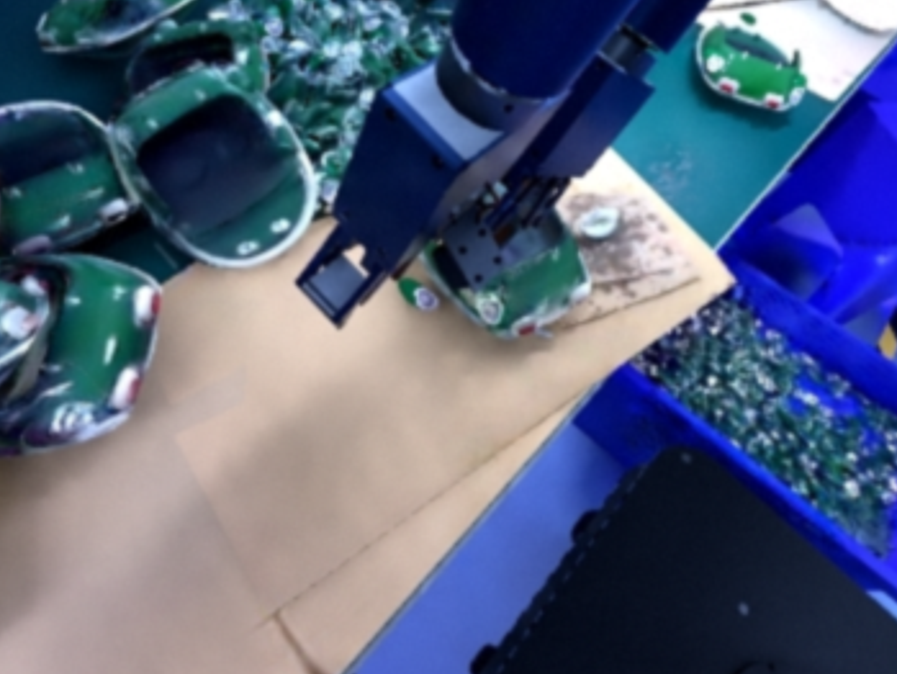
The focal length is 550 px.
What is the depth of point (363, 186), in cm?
22.1
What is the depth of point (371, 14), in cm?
61.0
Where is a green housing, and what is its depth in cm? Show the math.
Location: (227, 196)
Endpoints: (161, 80), (269, 259)
Apparent size = √((269 − 161)² + (259 − 80)²) = 209 px
True size ≈ 17.8 cm
Distance from the camera = focal length × true size ÷ apparent size = 550 × 17.8 ÷ 209 = 46.8 cm
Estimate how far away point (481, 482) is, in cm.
41.2
